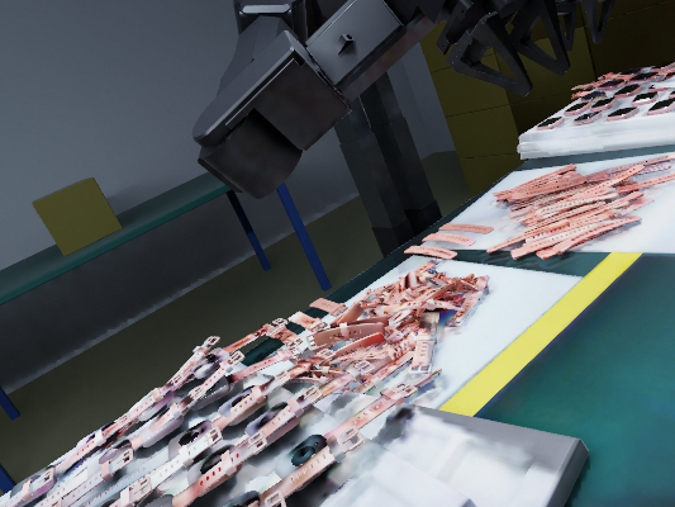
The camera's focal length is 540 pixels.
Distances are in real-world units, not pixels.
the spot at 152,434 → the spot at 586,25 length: 215.1 centimetres.
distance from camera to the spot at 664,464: 32.1 centimetres.
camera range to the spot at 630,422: 35.9 centimetres.
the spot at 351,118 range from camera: 113.2 centimetres.
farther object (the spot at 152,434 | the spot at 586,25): The spot at 586,25.
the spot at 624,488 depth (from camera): 31.7 centimetres.
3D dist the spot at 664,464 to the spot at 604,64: 210.2 centimetres.
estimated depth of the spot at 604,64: 205.4 centimetres.
